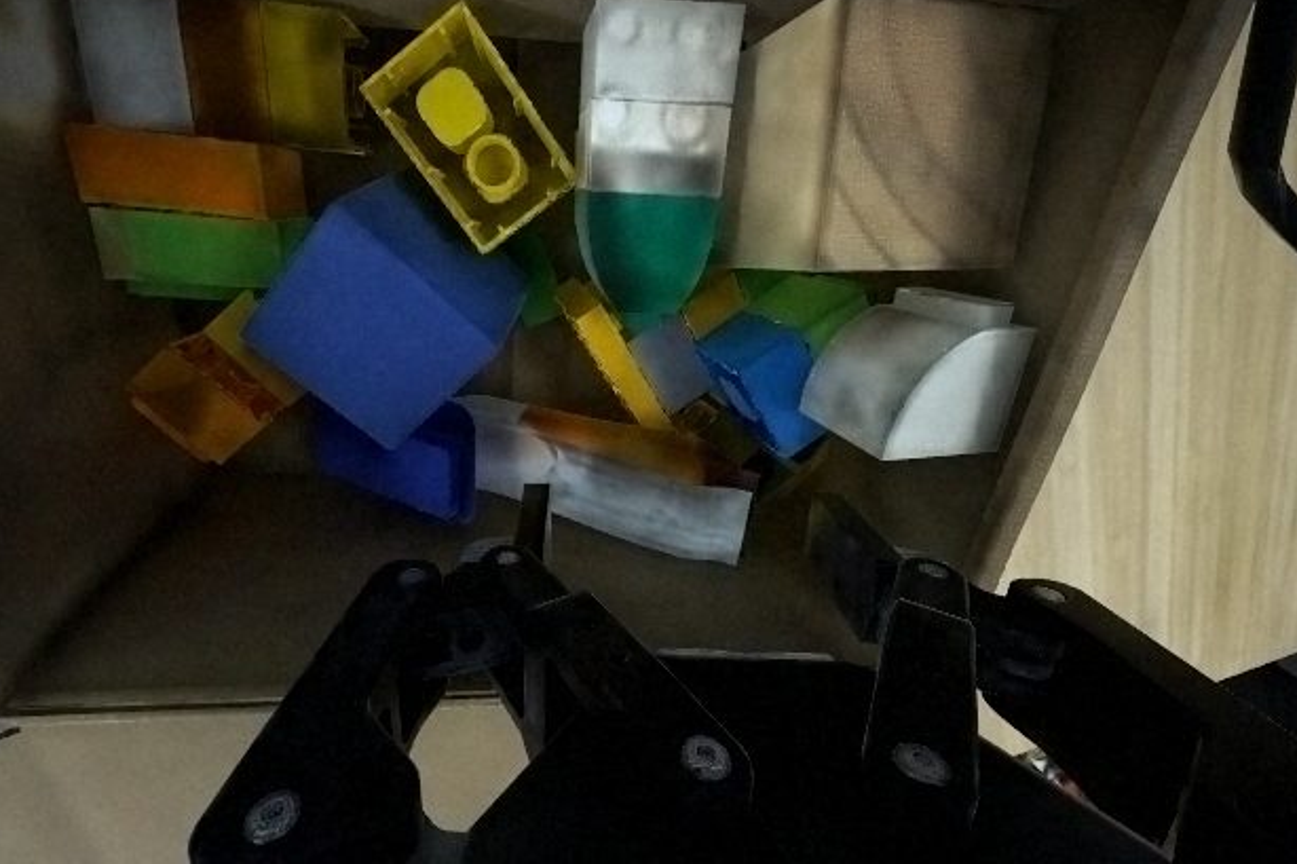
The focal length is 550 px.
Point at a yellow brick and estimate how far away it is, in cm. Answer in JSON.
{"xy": [508, 144], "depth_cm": 13.6}
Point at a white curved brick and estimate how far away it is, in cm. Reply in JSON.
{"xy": [943, 396], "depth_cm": 11.9}
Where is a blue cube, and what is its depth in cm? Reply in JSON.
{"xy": [398, 267], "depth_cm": 13.1}
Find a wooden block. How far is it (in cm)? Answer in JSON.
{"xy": [949, 125], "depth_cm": 11.2}
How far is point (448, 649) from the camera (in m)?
0.111
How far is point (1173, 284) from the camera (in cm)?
22.8
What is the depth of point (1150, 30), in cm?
9.9
